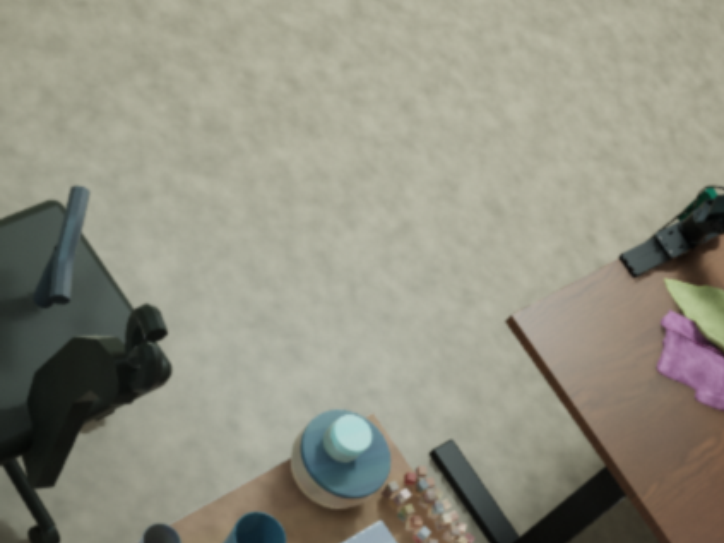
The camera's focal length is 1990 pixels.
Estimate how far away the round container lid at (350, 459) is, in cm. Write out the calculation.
True span ~ 18.0 cm
Edges: (311, 420), (379, 488)
Apparent span = sqrt((379 - 311)**2 + (488 - 420)**2) = 96 px
Distance = focal length * true span / apparent span = 1990 * 18.0 / 96 = 373.1 cm
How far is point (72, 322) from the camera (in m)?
4.01
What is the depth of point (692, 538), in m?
4.17
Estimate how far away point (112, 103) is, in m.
4.90
